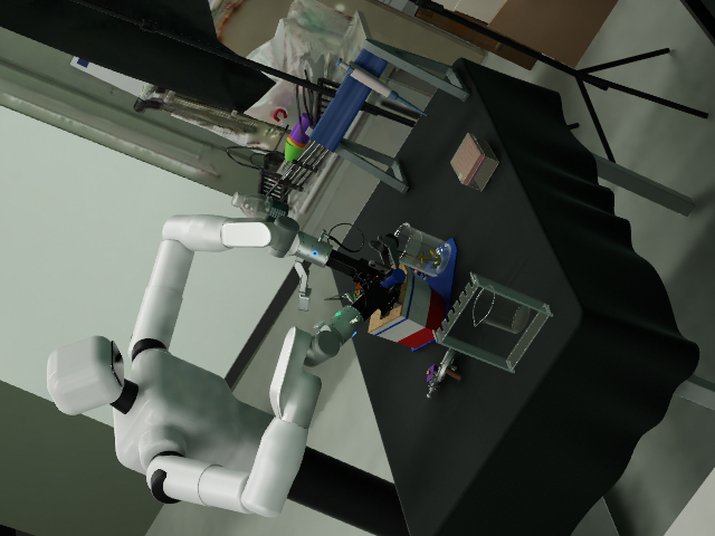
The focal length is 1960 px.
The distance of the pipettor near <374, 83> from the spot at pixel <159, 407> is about 93 cm.
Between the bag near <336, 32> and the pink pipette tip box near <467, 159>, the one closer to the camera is the pink pipette tip box.
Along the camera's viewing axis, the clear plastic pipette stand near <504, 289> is 385 cm out.
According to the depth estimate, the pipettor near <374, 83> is 458 cm from the camera.
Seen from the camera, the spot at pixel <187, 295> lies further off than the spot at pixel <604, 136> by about 101 cm.
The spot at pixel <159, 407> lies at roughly 426 cm from the camera.
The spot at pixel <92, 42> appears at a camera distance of 518 cm.
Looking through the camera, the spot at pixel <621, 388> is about 386 cm away.
